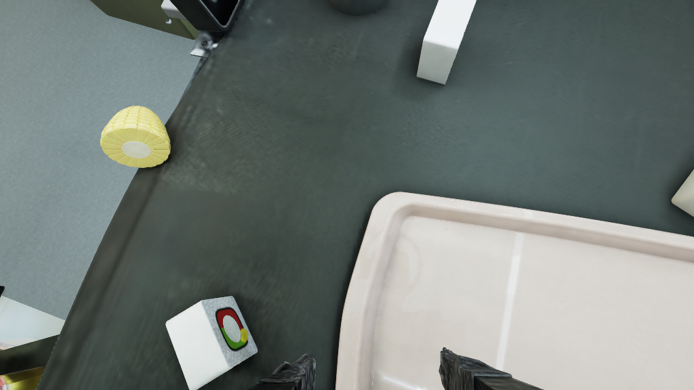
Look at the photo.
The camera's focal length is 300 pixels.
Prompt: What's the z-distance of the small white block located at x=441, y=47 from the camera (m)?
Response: 0.182

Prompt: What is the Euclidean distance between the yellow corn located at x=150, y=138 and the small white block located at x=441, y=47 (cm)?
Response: 19.3

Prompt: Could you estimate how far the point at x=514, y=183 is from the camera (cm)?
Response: 19.2

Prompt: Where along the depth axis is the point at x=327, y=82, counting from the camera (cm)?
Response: 22.4

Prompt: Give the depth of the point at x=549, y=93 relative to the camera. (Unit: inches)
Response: 8.1

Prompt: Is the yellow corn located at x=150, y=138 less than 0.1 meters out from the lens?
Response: No

